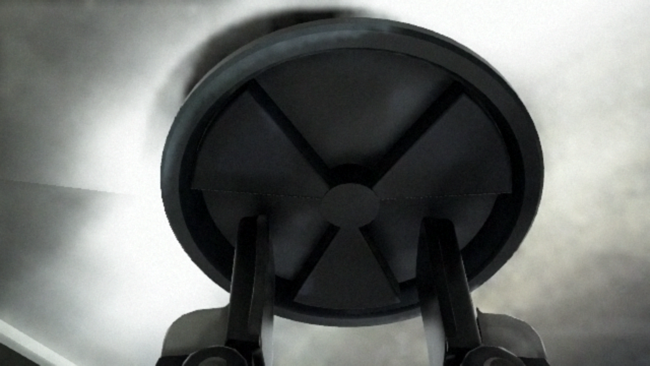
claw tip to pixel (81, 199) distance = 7.1 cm
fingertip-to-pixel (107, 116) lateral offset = 5.7 cm to the left
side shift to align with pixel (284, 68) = 1.4 cm to the left
